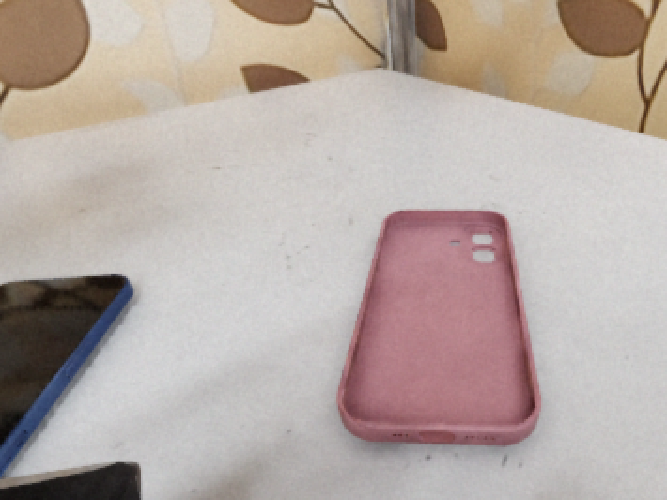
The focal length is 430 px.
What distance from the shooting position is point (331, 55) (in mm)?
659

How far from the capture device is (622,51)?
1.298ft

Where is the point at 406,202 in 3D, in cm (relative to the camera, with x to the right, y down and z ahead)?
(5.9, -3.2, 29.5)

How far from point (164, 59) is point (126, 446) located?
510mm

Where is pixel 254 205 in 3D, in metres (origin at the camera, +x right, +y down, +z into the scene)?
(-0.044, -0.028, 0.322)

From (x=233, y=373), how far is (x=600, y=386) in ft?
0.495

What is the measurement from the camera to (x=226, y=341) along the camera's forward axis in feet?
0.684

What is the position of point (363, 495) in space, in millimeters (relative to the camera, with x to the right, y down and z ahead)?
(13, 80, 133)

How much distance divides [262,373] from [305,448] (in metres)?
0.043

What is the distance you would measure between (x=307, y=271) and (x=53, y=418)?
4.71 inches

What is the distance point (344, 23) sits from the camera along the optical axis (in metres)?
0.649

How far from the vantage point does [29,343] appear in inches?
8.51

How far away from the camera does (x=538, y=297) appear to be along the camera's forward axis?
192 millimetres

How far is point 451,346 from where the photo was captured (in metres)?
0.174

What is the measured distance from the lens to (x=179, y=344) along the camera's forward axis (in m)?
0.212

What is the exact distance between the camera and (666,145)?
312mm
